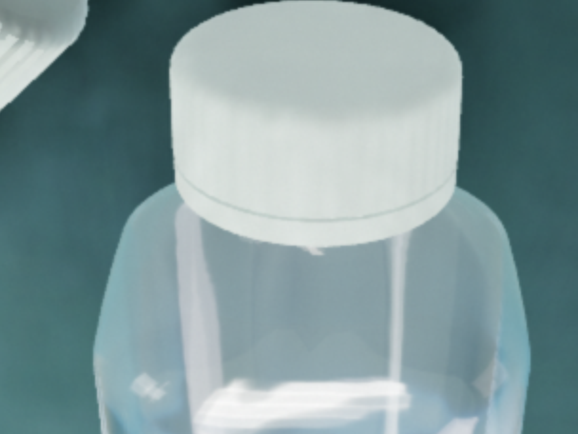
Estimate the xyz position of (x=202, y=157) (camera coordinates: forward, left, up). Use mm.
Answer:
(147, 9, 6)

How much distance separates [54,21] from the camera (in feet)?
0.477

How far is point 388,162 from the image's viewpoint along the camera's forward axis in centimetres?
14.3

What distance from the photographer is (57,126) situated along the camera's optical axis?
18.7 cm

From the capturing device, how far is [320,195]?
5.63 inches

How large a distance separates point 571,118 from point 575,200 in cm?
1.3

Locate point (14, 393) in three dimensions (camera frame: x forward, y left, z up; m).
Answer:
(0.210, 0.041, -0.027)

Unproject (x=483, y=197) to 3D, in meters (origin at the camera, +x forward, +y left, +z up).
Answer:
(0.190, -0.027, 0.003)

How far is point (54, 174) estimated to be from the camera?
0.626 feet

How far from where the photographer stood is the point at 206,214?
150mm

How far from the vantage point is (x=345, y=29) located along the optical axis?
0.157 metres

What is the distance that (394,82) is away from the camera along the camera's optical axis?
145 mm

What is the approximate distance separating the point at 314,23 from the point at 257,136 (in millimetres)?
23

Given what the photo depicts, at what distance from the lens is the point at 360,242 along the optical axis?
147mm
